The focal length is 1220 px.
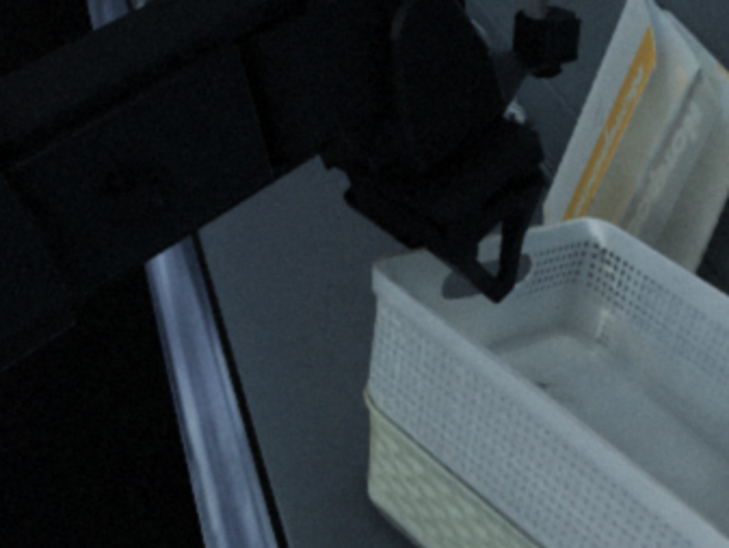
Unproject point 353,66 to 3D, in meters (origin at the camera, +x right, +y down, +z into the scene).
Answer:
(-0.004, -0.086, 0.507)

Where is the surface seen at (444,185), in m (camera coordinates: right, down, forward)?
(0.037, -0.041, 0.568)

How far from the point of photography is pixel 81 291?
1.511 ft

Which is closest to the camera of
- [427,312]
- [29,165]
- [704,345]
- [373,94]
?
[29,165]

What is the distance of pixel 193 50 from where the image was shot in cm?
46.1

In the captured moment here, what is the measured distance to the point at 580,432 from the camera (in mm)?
518

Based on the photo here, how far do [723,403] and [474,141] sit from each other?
0.701 ft

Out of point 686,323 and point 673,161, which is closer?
point 686,323

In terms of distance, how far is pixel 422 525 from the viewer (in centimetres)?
64.8

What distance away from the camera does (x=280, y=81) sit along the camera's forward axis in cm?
49.0

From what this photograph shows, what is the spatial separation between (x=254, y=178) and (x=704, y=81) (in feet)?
1.179

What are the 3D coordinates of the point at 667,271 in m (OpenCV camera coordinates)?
(0.172, -0.001, 0.689)

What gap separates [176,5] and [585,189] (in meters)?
0.422

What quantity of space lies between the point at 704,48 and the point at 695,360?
21.4 centimetres

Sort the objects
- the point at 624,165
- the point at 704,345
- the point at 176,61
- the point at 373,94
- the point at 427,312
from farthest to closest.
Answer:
the point at 624,165
the point at 704,345
the point at 427,312
the point at 373,94
the point at 176,61

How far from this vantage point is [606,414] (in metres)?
0.670

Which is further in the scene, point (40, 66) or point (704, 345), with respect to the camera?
point (704, 345)

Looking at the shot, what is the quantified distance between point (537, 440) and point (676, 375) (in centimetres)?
17.3

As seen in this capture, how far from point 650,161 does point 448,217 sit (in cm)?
27.3

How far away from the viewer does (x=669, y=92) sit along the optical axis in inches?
30.38

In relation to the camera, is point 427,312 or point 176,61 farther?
point 427,312

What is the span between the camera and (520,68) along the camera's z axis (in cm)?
60.4

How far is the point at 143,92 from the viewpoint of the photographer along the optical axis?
1.478 ft
